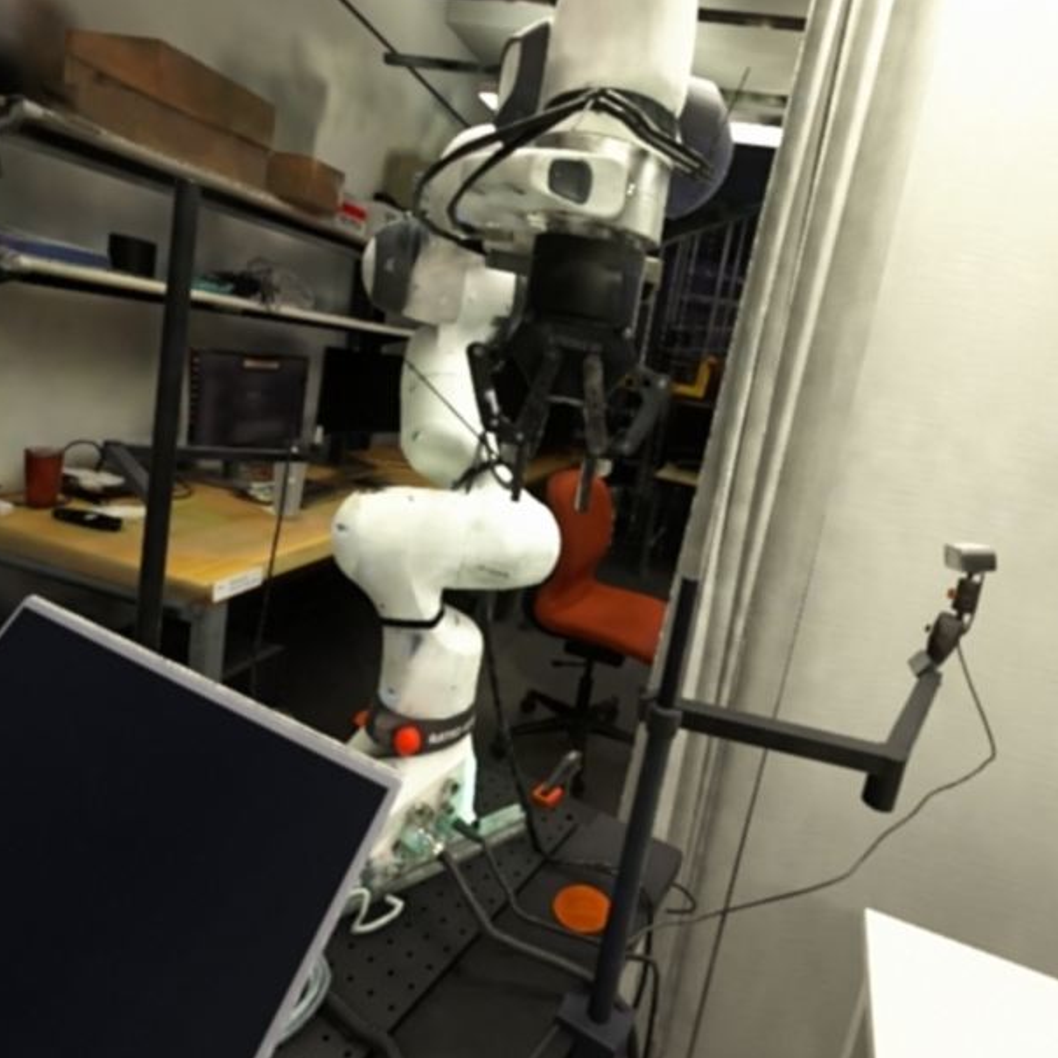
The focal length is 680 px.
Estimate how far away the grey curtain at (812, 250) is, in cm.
115.8
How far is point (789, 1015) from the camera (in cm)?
131.1
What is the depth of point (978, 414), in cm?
113.9
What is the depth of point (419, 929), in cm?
70.2
